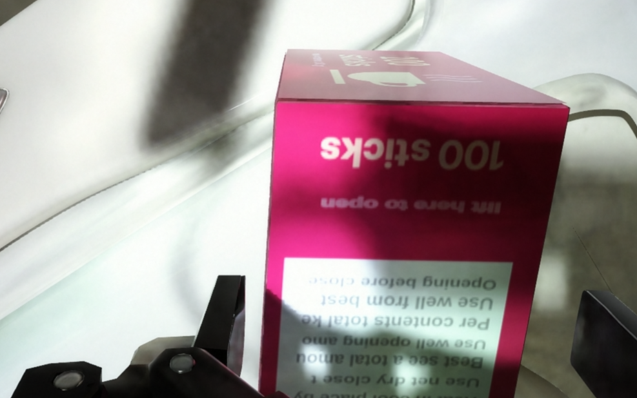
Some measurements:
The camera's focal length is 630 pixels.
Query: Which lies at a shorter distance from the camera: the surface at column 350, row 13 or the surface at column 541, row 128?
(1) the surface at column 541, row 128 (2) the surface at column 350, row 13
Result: 1
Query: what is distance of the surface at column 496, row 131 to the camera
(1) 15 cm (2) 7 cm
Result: 1
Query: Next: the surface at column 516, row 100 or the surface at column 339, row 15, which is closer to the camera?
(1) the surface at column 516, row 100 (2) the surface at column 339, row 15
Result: 1
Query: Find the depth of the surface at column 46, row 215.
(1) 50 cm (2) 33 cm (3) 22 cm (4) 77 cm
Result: 2
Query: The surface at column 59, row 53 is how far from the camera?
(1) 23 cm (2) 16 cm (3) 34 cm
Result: 3
